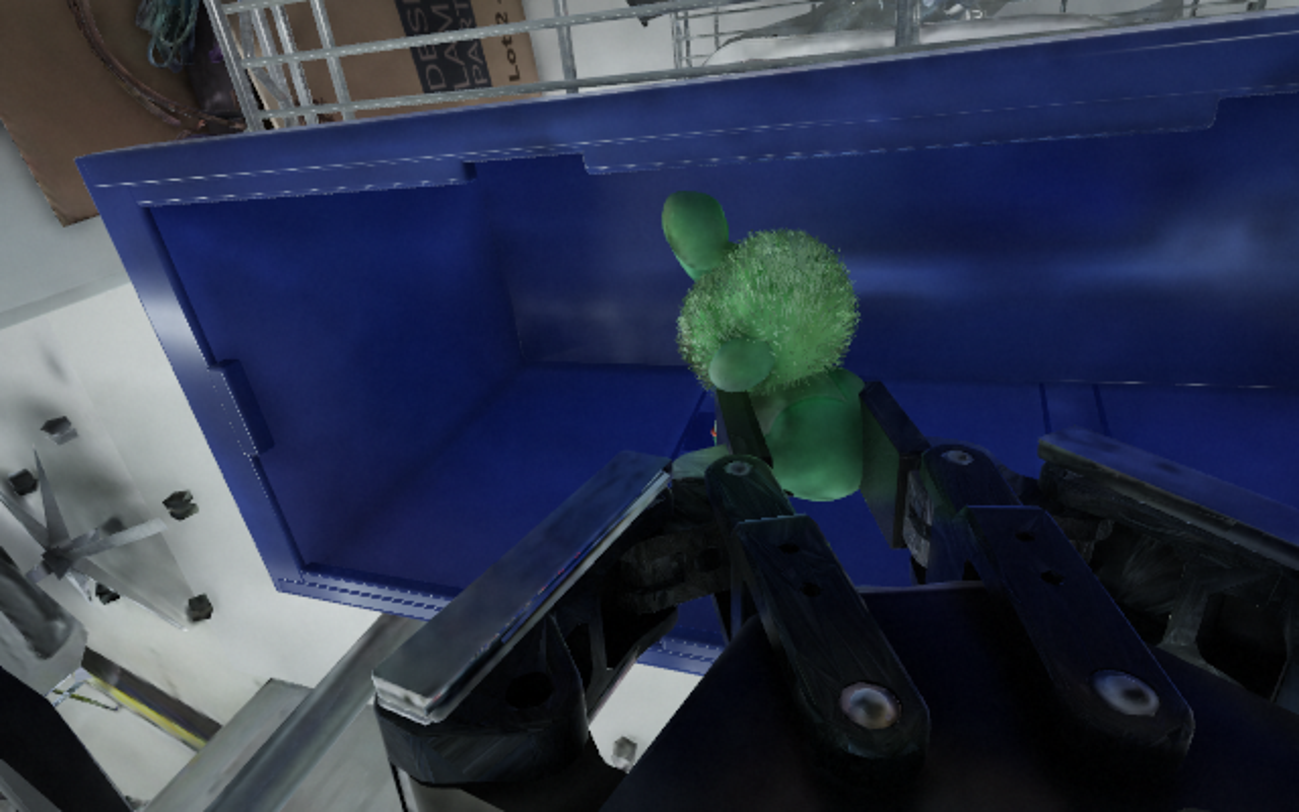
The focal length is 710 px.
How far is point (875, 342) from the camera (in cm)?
26.0
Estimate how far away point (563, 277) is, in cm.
29.2
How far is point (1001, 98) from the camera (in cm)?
10.1
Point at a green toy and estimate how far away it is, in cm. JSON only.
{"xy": [810, 425], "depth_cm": 15.5}
